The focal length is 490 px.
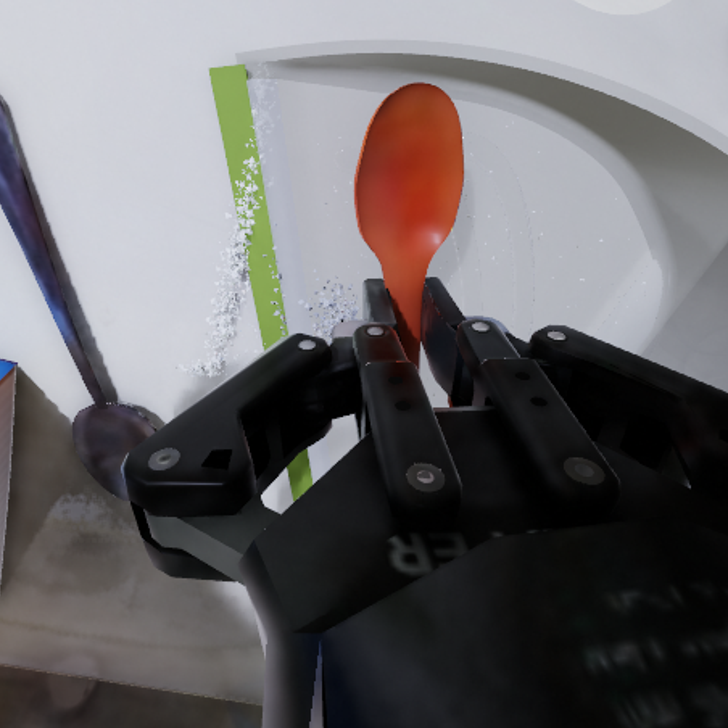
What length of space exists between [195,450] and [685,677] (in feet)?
0.247

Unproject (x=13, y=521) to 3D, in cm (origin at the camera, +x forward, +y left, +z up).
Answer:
(23.5, 17.4, -7.7)

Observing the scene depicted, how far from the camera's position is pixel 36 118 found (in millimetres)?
150

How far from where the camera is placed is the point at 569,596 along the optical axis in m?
0.043

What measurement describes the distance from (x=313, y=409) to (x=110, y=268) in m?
0.107

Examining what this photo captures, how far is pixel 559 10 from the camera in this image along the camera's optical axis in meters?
0.158

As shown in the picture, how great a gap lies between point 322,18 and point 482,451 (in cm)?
13.8

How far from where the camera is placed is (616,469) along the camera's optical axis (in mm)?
92

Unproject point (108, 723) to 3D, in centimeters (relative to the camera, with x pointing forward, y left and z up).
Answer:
(29.9, 15.8, -22.0)

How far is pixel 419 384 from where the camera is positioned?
0.102m

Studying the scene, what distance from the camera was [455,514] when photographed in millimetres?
78

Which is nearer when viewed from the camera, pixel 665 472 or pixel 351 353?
pixel 665 472

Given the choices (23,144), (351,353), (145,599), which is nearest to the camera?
(351,353)

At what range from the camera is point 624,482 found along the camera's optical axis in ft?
0.292

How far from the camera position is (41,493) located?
22.8 cm

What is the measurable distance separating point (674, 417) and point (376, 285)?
91 millimetres

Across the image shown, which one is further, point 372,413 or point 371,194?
point 371,194
